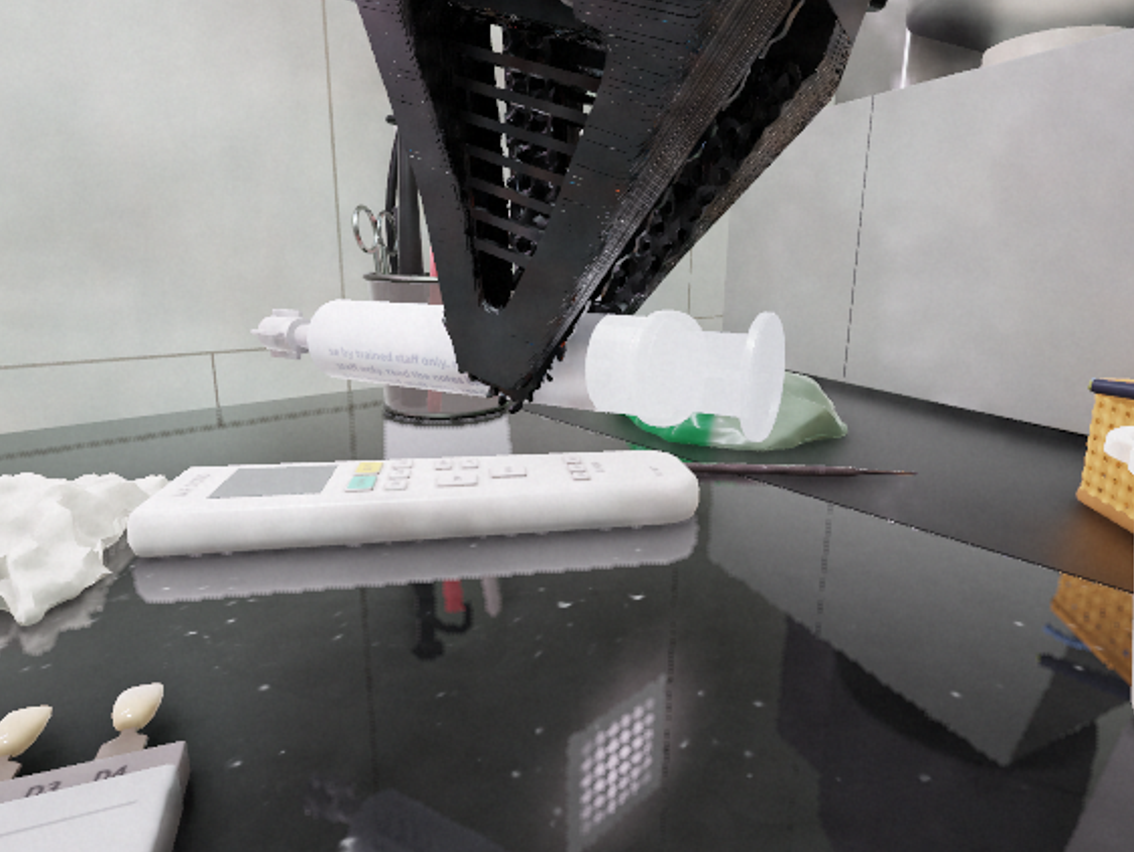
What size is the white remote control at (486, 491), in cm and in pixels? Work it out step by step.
Actual size: about 17.0 cm
Edge pixels: (131, 514), (696, 479)
Size in pixels = sqrt((696 - 131)^2 + (514 - 479)^2) = 566 px
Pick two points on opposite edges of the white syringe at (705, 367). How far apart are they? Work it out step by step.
Actual size: about 3.8 cm
Edge pixels: (565, 345), (782, 380)
Size in pixels = sqrt((782 - 565)^2 + (380 - 345)^2) = 220 px
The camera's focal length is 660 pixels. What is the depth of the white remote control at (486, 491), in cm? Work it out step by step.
Depth = focal length * actual size / size in pixels = 660 * 17.0 / 566 = 19.8 cm
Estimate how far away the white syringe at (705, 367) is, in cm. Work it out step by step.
Depth = focal length * actual size / size in pixels = 660 * 3.8 / 220 = 11.4 cm
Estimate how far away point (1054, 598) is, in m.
0.182
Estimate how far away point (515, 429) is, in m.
0.345
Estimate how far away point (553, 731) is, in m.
0.125
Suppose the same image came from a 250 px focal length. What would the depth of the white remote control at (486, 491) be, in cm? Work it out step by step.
Depth = focal length * actual size / size in pixels = 250 * 17.0 / 566 = 7.5 cm
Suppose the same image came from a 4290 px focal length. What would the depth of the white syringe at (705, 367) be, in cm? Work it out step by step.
Depth = focal length * actual size / size in pixels = 4290 * 3.8 / 220 = 74.1 cm
